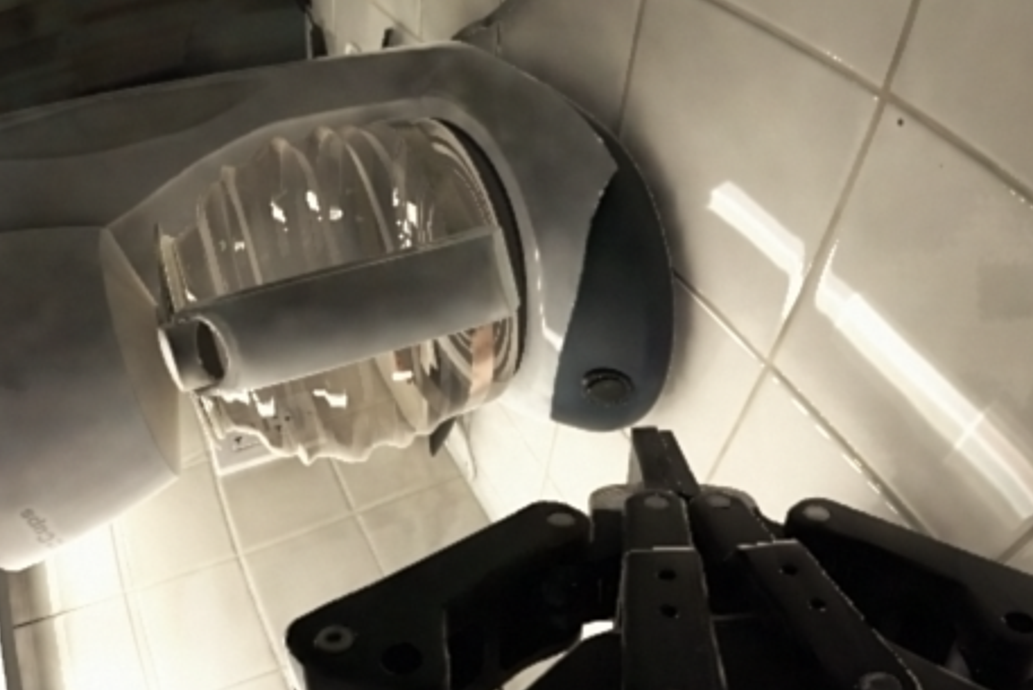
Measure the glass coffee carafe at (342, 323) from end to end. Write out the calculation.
Physical size ≈ 13.4 cm
Edges: (280, 136), (382, 443)
Size in the image = √((382 − 280)² + (443 − 136)²) = 324 px
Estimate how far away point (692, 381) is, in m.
0.289
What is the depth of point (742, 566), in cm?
9.6
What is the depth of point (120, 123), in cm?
25.1
